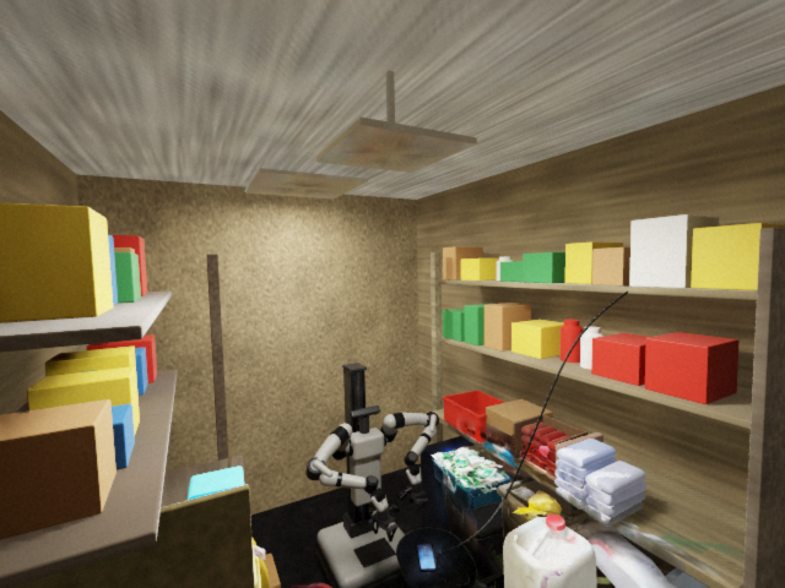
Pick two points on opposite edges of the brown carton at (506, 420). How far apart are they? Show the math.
Real size ≈ 29.6 cm
Endpoints: (491, 445), (520, 399)
Size in pixels = √((520 - 491)² + (445 - 399)²) = 54 px
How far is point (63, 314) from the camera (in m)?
0.787
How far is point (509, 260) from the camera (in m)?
2.164
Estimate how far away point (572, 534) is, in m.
1.403
